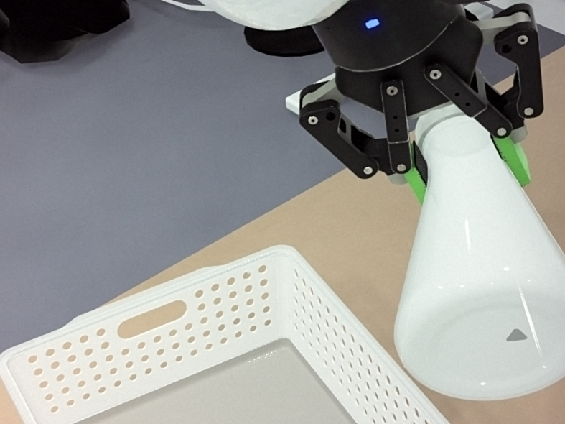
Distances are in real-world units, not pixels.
Between the spot at [143, 315] and the spot at [381, 229], the distance is 0.20 m.
Looking through the camera, the spot at [74, 175] is about 2.73 m away.
Of the spot at [143, 315] and the spot at [193, 233], the one nearer the lens is the spot at [143, 315].
